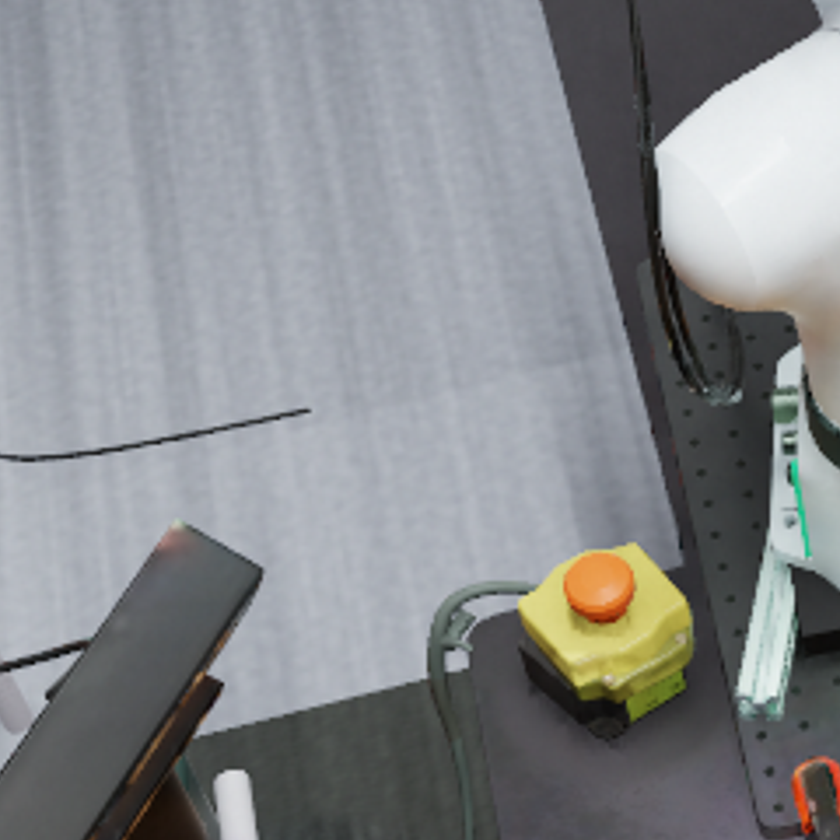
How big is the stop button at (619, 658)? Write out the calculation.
Actual span: about 10.1 cm
Edge pixels: (557, 567), (655, 709)
Apparent span = sqrt((655 - 557)^2 + (709 - 567)^2) = 173 px
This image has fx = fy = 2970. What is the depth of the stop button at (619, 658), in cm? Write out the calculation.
Distance from the camera = focal length * actual span / apparent span = 2970 * 10.1 / 173 = 173.4 cm
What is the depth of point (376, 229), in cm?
323.1
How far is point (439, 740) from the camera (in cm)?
278.6
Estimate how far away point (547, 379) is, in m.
3.064
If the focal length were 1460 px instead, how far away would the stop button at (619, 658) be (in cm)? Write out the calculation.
Distance from the camera = focal length * actual span / apparent span = 1460 * 10.1 / 173 = 85.2 cm
